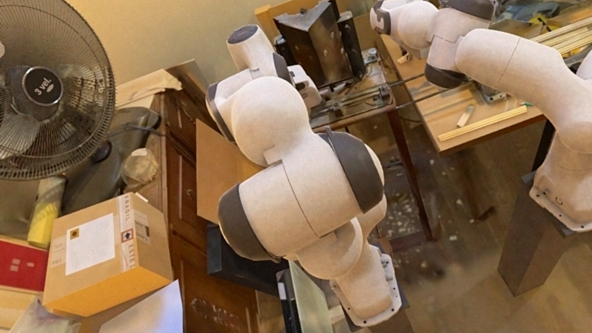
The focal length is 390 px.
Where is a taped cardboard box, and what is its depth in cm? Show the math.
Pixel: (97, 245)
Edge pixels: (84, 208), (119, 304)
Size in the image = √((119 − 84)² + (304 − 208)²) = 102 px
Physical size ≈ 33.0 cm
Depth = focal length × physical size ÷ size in the image = 390 × 33.0 ÷ 102 = 126.2 cm
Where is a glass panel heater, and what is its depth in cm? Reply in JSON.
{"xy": [312, 323], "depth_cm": 153.2}
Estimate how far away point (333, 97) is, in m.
1.292
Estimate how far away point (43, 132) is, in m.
1.239
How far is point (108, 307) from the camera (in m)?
1.285
